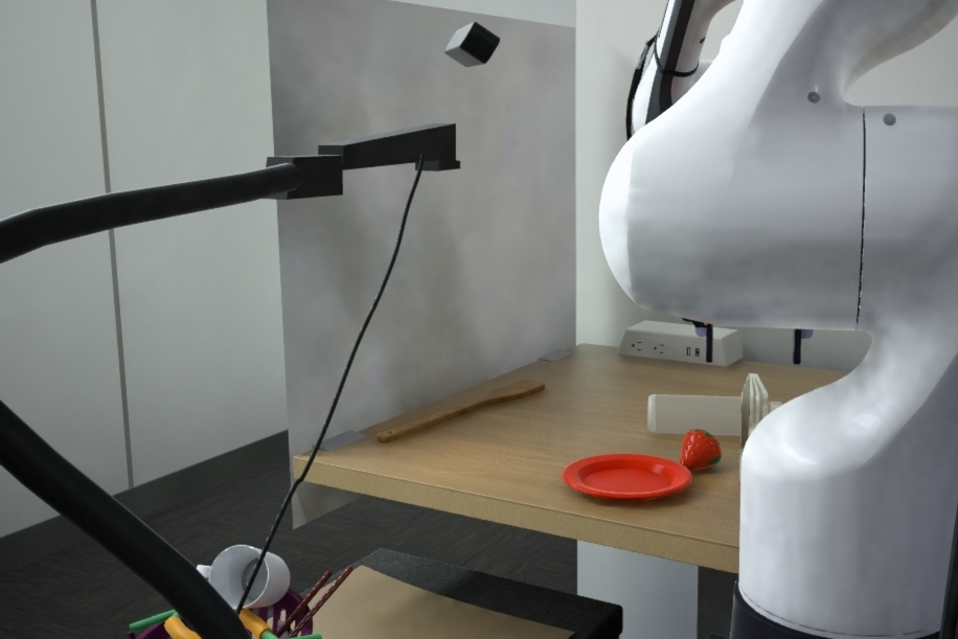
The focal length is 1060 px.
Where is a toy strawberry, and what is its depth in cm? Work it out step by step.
Location: (698, 444)
Opposite edges: (700, 429), (700, 469)
Span in the image = 469 - 429 = 40 px
Actual span ≈ 4.4 cm
Depth = focal length × actual span / span in the image = 1060 × 4.4 / 40 = 116.6 cm
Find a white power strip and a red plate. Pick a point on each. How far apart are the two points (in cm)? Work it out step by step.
White power strip: pixel (660, 342), depth ≈ 171.7 cm
Red plate: pixel (644, 479), depth ≈ 114.8 cm
Offset in the image plane ≈ 15.3 cm
Depth offset = 171.7 - 114.8 = 56.9 cm
Distance = √(offset in the image plane² + depth offset²) = √(15.3² + 56.9²) = 58.9 cm
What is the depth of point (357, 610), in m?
1.285
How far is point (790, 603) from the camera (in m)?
0.515
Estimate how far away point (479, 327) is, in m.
1.581
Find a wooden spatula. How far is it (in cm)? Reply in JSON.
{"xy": [392, 434], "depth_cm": 130.1}
